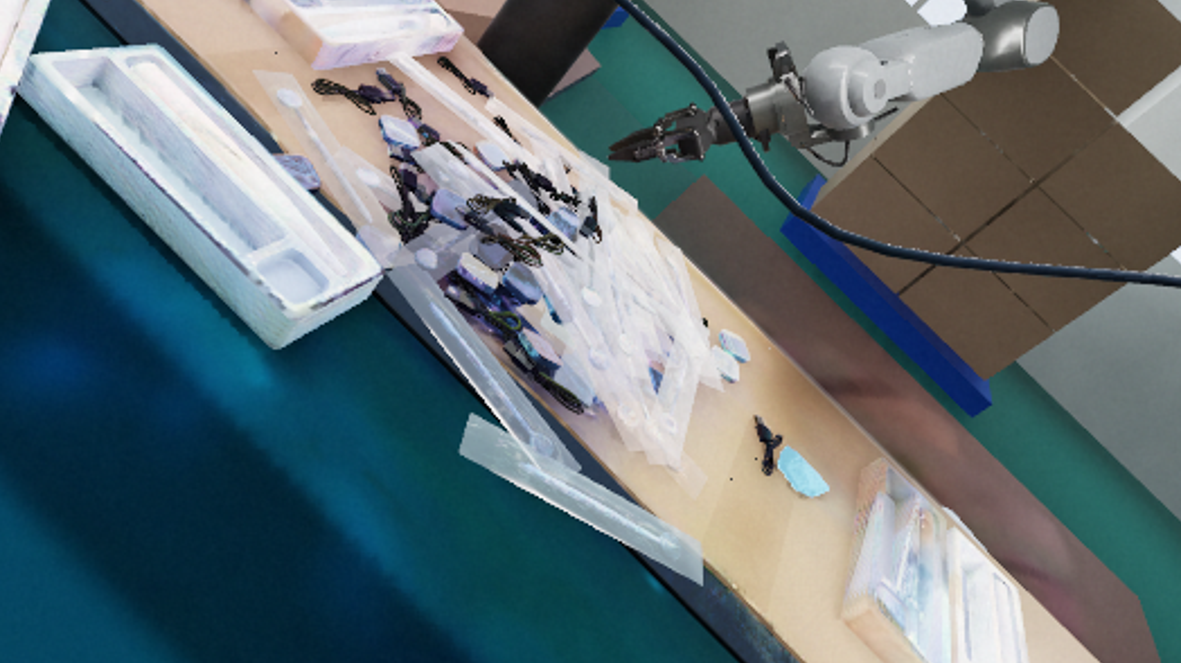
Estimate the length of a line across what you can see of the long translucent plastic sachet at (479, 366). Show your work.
True size ≈ 18.2 cm
Endpoints: (421, 292), (558, 466)
Apparent size = √((558 - 421)² + (466 - 292)²) = 221 px
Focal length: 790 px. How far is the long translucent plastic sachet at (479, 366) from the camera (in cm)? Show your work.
Depth = focal length × true size / apparent size = 790 × 18.2 / 221 = 65.1 cm
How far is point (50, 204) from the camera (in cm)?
51.4
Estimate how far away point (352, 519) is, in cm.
50.0
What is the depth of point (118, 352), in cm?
47.5
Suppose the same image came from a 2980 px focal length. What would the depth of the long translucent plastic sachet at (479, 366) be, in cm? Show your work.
Depth = focal length × true size / apparent size = 2980 × 18.2 / 221 = 245.4 cm
